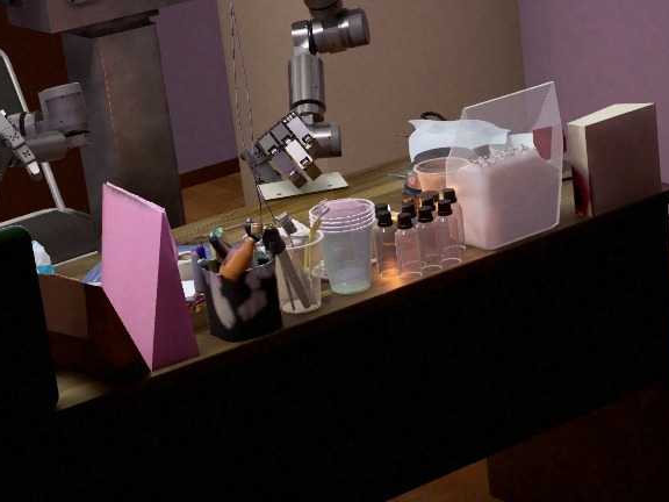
<question>Quick check: how far is the white box at (x=602, y=143) from point (x=207, y=265)? Use a full sentence.</question>
<answer>In the real scene, the white box at (x=602, y=143) and point (x=207, y=265) are separated by 0.73 meters, point to point.</answer>
<question>What is the depth value of the pen holder at (x=253, y=313)? Use a full sentence.</question>
<answer>Relative to the camera, the pen holder at (x=253, y=313) sits at a depth of 2.75 meters.</answer>
<question>which is nearer, point (x=22, y=367) or point (x=477, y=452)
Use a full sentence.</question>
<answer>Depth-wise, of point (x=22, y=367) and point (x=477, y=452), the nearer is point (x=22, y=367).</answer>
<question>Find the depth of the white box at (x=602, y=143). Use a full sentence.</question>
<answer>The image puts the white box at (x=602, y=143) at a depth of 3.09 meters.</answer>
